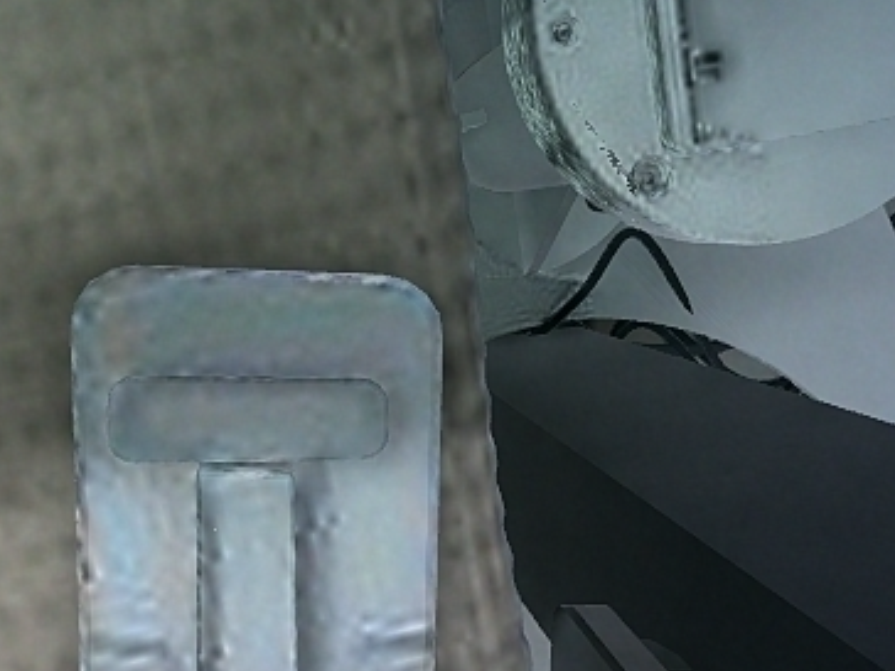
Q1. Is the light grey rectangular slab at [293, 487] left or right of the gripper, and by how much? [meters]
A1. 0.006 to the right

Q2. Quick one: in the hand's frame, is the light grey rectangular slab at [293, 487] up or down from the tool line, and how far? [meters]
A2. 0.017 up

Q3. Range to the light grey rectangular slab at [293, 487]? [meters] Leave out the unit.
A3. 0.180

